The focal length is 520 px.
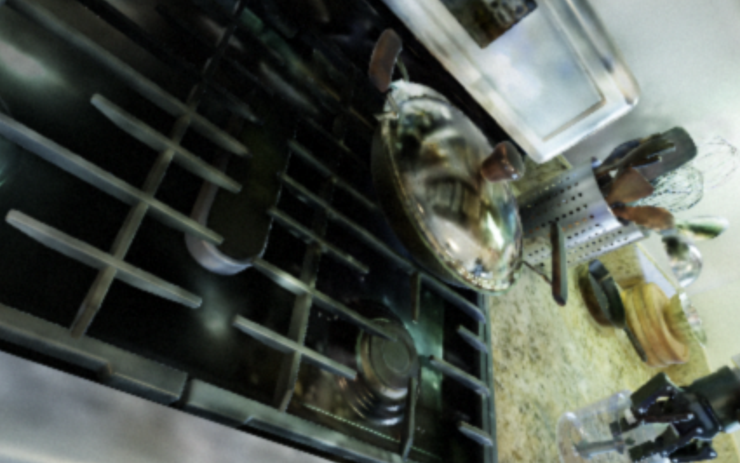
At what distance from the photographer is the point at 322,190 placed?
554 mm

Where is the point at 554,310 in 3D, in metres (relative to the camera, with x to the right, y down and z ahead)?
(0.329, 0.140, 0.895)

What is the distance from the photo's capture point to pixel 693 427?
64.5 centimetres

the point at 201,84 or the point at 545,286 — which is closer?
the point at 201,84

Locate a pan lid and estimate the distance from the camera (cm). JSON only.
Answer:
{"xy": [443, 187], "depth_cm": 53.3}

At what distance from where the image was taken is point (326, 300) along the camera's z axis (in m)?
0.48

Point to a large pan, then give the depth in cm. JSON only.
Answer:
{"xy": [383, 47], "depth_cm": 51.9}

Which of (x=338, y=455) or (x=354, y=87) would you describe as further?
(x=354, y=87)

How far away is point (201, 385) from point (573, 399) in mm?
648

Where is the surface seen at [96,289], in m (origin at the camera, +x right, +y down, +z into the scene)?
(-0.172, 0.037, 0.340)

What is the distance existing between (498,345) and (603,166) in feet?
1.05

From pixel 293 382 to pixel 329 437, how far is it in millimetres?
58

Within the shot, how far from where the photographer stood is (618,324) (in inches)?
41.00

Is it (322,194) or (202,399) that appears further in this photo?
(322,194)

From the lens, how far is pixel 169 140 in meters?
0.43

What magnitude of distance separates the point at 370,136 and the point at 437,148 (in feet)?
0.40

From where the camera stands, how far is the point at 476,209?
55.4 centimetres

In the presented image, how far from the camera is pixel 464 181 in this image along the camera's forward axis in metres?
0.55

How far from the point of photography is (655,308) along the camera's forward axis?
1.08 metres
